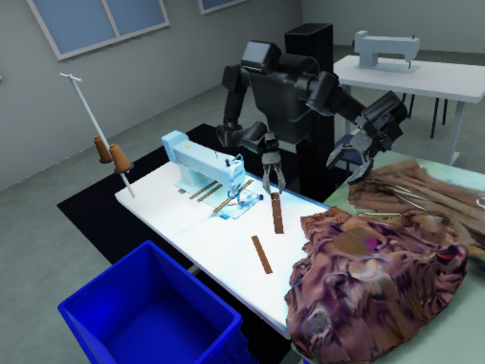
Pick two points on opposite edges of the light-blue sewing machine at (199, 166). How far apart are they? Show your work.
True size ≈ 53.8 cm
Edge pixels: (163, 145), (257, 202)
Apparent size = √((257 − 163)² + (202 − 145)²) = 110 px
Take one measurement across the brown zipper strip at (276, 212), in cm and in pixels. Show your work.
True size ≈ 17.2 cm
Edge pixels: (274, 192), (279, 233)
Apparent size = √((279 − 274)² + (233 − 192)²) = 41 px
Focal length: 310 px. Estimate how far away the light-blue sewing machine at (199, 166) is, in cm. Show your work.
Depth = focal length × true size ÷ apparent size = 310 × 53.8 ÷ 110 = 151.6 cm
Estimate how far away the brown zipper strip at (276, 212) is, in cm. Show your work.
Depth = focal length × true size ÷ apparent size = 310 × 17.2 ÷ 41 = 130.0 cm
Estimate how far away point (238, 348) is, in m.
1.143
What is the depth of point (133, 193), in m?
1.579
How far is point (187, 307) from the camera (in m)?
1.510
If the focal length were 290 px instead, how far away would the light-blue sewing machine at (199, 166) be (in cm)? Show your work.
Depth = focal length × true size ÷ apparent size = 290 × 53.8 ÷ 110 = 141.8 cm
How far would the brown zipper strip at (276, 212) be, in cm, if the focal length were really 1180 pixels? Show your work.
Depth = focal length × true size ÷ apparent size = 1180 × 17.2 ÷ 41 = 495.0 cm
